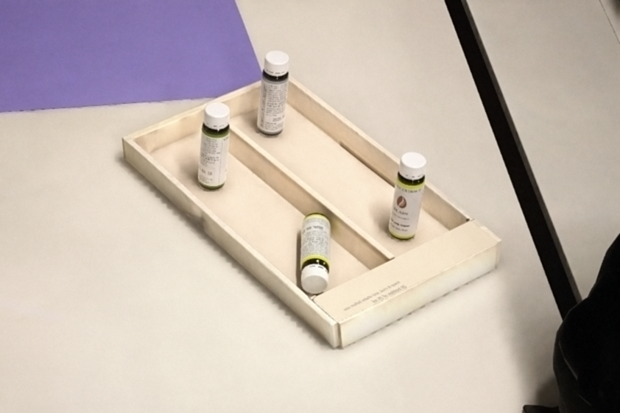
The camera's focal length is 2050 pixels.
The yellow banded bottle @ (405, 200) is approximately 0.02 m in width.
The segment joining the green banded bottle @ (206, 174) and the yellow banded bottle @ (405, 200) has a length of 0.17 m.
